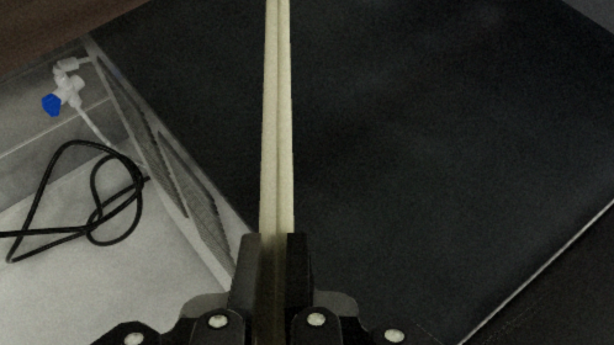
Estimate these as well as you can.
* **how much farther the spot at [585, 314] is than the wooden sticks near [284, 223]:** 18.7 cm.
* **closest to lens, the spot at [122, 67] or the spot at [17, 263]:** The spot at [122, 67].
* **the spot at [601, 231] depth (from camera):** 38.9 cm.
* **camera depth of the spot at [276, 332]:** 15.9 cm.
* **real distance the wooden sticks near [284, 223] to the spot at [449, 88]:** 32.2 cm.
